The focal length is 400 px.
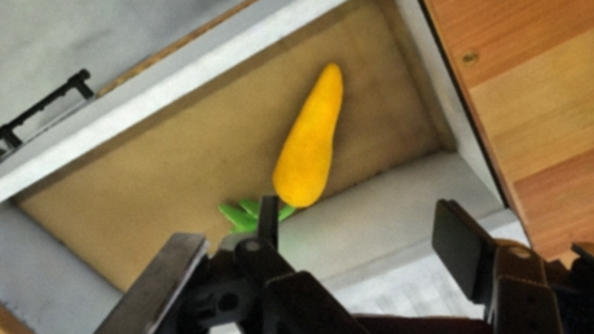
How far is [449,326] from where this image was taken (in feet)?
0.313

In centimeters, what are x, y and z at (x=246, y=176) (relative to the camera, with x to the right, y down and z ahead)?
(-4.1, 0.7, 31.8)

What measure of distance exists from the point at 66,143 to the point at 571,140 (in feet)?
0.862

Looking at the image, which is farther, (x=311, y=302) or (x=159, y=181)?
(x=159, y=181)

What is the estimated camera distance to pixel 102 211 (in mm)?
326

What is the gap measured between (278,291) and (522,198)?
0.178 meters

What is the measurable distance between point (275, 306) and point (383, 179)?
24.3cm

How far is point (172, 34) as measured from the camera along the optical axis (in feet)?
2.368

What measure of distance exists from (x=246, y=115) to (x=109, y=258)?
18.9 centimetres

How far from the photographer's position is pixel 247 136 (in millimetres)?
297

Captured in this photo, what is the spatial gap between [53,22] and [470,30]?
2.537 feet

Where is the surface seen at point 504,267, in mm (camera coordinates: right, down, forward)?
(56, 27, 114)

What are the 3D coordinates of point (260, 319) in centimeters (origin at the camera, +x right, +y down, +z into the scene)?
(-1.1, 4.5, 12.3)

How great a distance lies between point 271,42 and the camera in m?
0.191

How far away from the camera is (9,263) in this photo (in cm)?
29.0

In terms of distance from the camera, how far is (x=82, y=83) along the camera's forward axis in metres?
0.596

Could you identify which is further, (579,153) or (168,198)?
(168,198)

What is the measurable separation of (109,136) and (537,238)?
0.244 meters

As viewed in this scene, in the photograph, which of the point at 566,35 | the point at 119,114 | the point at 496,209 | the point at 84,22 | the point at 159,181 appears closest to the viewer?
the point at 566,35

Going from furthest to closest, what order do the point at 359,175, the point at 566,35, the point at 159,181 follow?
1. the point at 359,175
2. the point at 159,181
3. the point at 566,35

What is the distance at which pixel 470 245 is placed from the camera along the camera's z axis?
0.137 meters

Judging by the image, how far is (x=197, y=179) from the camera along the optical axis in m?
0.314

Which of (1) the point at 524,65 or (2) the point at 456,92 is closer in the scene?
(1) the point at 524,65
